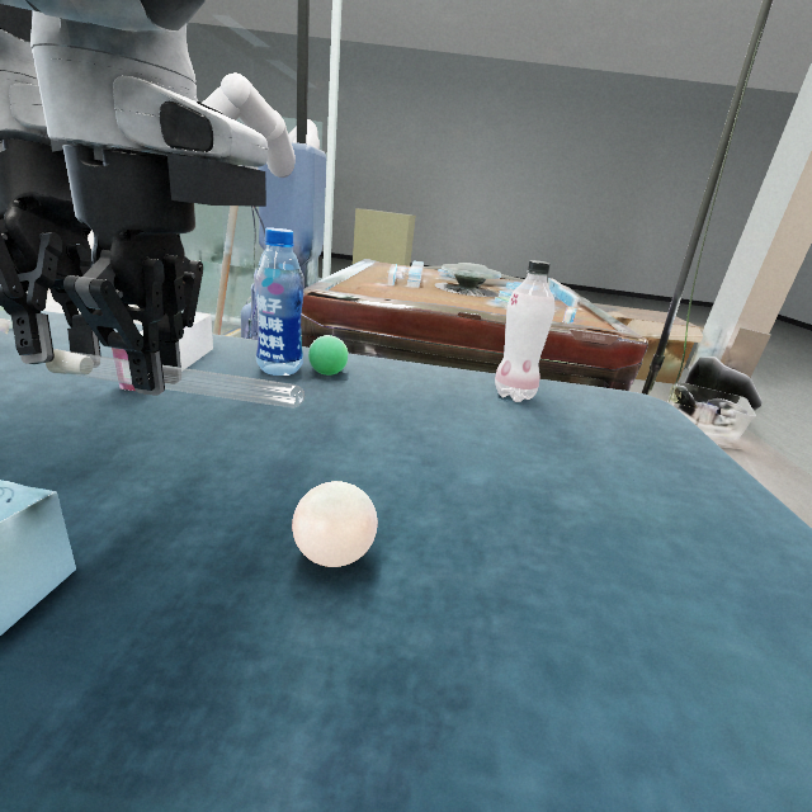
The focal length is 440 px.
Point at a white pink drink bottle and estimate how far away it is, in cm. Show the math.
Pixel: (536, 298)
Opposite edges: (514, 400), (536, 275)
Size in the image = √((536 - 514)² + (400 - 275)²) = 127 px
True size ≈ 18.5 cm
Distance = focal length × true size / size in the image = 440 × 18.5 / 127 = 64.1 cm
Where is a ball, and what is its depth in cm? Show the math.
Pixel: (329, 524)
Opposite edges: (334, 482), (334, 567)
Size in the image = 567 - 482 = 85 px
True size ≈ 6.1 cm
Distance = focal length × true size / size in the image = 440 × 6.1 / 85 = 31.6 cm
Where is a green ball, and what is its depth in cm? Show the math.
Pixel: (326, 350)
Opposite edges: (327, 334), (327, 375)
Size in the image = 375 - 334 = 41 px
True size ≈ 6.2 cm
Distance = focal length × true size / size in the image = 440 × 6.2 / 41 = 66.5 cm
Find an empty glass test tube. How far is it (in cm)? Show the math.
Pixel: (254, 391)
Opposite edges: (163, 377), (304, 397)
Size in the image = √((304 - 163)² + (397 - 377)²) = 142 px
True size ≈ 11.6 cm
Distance = focal length × true size / size in the image = 440 × 11.6 / 142 = 35.9 cm
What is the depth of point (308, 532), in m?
0.312
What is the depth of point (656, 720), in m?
0.262
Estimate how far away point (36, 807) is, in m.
0.195
